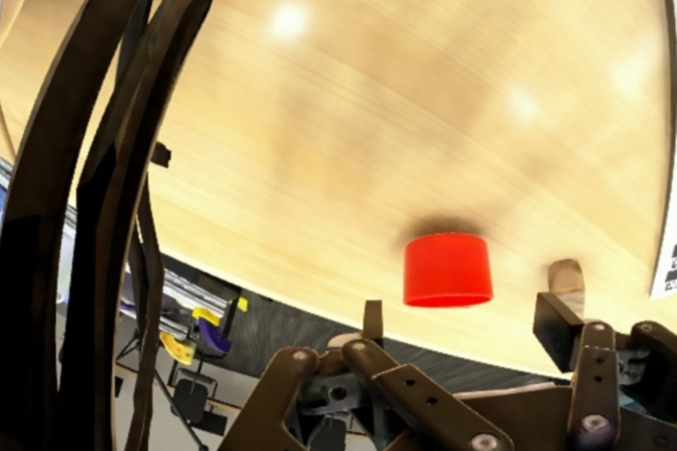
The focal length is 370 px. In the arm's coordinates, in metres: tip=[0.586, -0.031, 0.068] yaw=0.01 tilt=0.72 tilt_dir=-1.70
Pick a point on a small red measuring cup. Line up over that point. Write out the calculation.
Small red measuring cup: at (458, 270)
Going straight down, the gripper lands at: (458, 208)
Error right in the picture ≈ 0.001 m
Error up in the picture ≈ -0.009 m
Picture right, in the arm's axes = (cos(yaw), sin(yaw)) = (cos(0.01), sin(0.01)) = (1.000, 0.010)
Picture up, in the arm's axes = (-sin(yaw), cos(yaw)) = (-0.010, 1.000)
Move = error right × picture right + error up × picture up = 0.001 × (1.000, 0.010) + (-0.009) × (-0.010, 1.000) = (0.001, -0.009) m
New position = tip + move = (0.586, -0.031) + (0.001, -0.009) = (0.587, -0.040) m
Length of the move = √(0.001² + (-0.009)²) = 0.009 m
Lined up before moving (within 0.02 m)? 0.009 < 0.02, so yes
